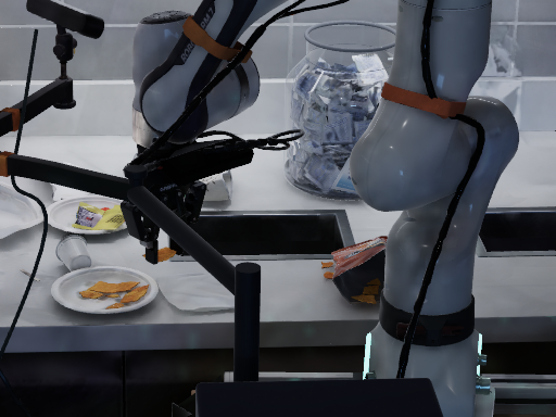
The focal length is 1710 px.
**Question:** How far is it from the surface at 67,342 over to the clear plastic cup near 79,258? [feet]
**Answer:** 0.6 feet

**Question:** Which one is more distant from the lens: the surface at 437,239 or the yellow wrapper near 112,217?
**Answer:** The yellow wrapper near 112,217

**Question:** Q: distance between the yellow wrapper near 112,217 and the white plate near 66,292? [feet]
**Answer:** 0.8 feet

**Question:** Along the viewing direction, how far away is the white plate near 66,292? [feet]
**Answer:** 8.1 feet

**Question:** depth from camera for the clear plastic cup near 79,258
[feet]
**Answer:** 8.3 feet

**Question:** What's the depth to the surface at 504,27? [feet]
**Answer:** 10.1 feet

